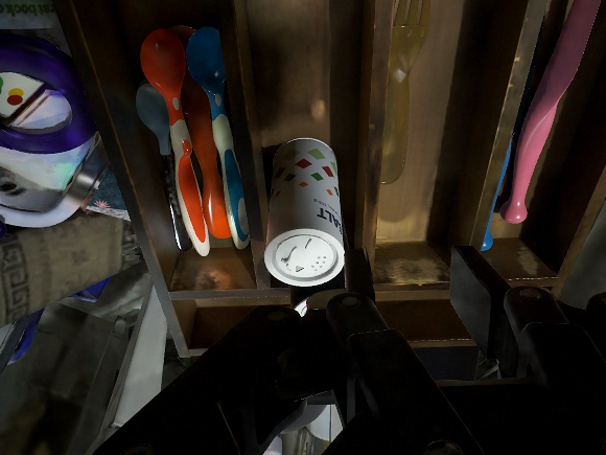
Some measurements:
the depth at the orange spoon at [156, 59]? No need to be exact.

25cm

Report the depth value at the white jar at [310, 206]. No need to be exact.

26cm

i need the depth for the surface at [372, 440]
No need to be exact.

8cm

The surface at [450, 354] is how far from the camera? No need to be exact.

45cm

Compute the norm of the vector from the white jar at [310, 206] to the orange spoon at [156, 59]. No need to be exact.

11cm

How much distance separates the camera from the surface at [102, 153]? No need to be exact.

80cm

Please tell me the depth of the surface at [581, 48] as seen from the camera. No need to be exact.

25cm

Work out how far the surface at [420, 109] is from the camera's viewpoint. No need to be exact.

30cm

